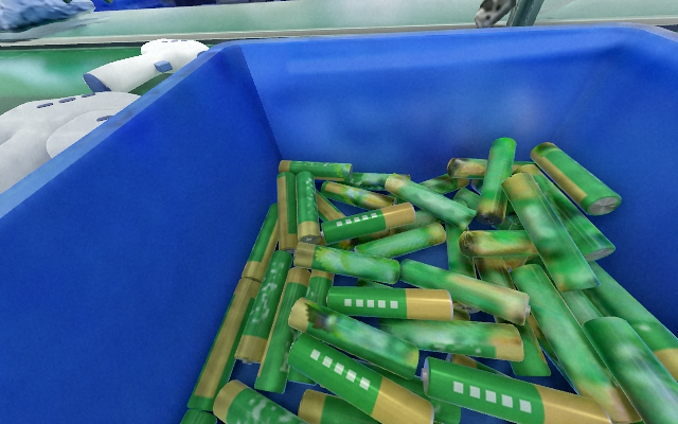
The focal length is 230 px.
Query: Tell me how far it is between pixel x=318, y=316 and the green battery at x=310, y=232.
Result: 3.5 centimetres
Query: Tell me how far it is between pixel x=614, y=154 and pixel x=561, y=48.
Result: 4.6 centimetres
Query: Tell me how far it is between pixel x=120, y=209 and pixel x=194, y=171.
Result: 2.7 centimetres
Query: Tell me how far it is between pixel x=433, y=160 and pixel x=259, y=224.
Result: 10.2 centimetres
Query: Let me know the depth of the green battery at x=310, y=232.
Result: 10.1 centimetres
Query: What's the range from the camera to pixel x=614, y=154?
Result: 8.7 centimetres
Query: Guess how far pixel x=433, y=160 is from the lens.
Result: 13.1 centimetres
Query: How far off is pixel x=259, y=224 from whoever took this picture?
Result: 11.8 centimetres
